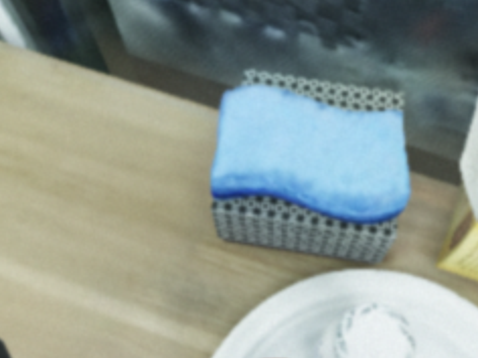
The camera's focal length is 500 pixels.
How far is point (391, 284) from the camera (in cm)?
31.8
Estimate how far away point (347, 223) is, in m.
0.295
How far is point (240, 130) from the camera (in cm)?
28.8
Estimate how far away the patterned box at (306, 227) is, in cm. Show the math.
Real size ≈ 10.8 cm
Opposite edges: (212, 212), (394, 241)
Size in pixels = √((394 - 212)² + (241 - 212)²) = 184 px
Depth = focal length · real size / size in pixels = 500 · 10.8 / 184 = 29.3 cm
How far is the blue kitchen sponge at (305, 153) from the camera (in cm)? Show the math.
Real size ≈ 11.0 cm
Opposite edges: (217, 138), (409, 172)
Size in pixels = √((409 - 217)² + (172 - 138)²) = 195 px
Depth = focal length · real size / size in pixels = 500 · 11.0 / 195 = 28.2 cm
